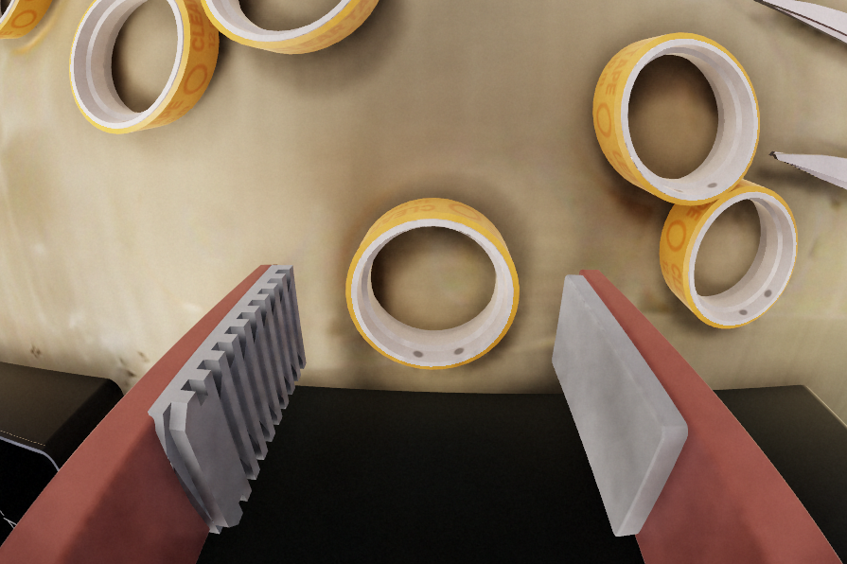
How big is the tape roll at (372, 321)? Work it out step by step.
Physical span ≈ 3.5 cm
Opposite edges: (390, 359), (479, 212)
Span in pixels = √((479 − 390)² + (359 − 212)²) = 172 px
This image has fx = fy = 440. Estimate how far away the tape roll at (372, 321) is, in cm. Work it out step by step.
Distance = focal length × physical span ÷ span in pixels = 440 × 3.5 ÷ 172 = 9.0 cm
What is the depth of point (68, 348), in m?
0.110
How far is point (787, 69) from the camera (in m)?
0.069
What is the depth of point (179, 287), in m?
0.100
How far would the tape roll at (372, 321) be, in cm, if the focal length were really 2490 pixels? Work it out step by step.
Distance = focal length × physical span ÷ span in pixels = 2490 × 3.5 ÷ 172 = 50.7 cm
